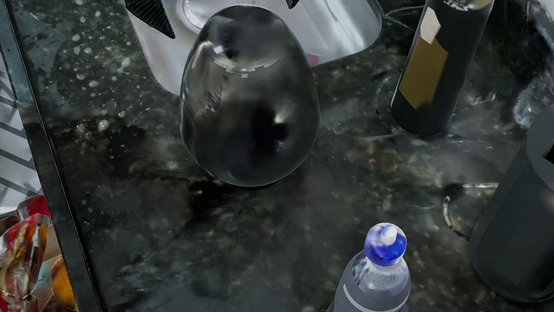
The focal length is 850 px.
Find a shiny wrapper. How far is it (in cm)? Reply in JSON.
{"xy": [21, 240], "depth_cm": 88.4}
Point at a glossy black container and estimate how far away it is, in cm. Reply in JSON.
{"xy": [230, 91], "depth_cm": 72.8}
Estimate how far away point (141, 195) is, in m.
0.870
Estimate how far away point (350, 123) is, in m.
0.927
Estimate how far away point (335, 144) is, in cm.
91.2
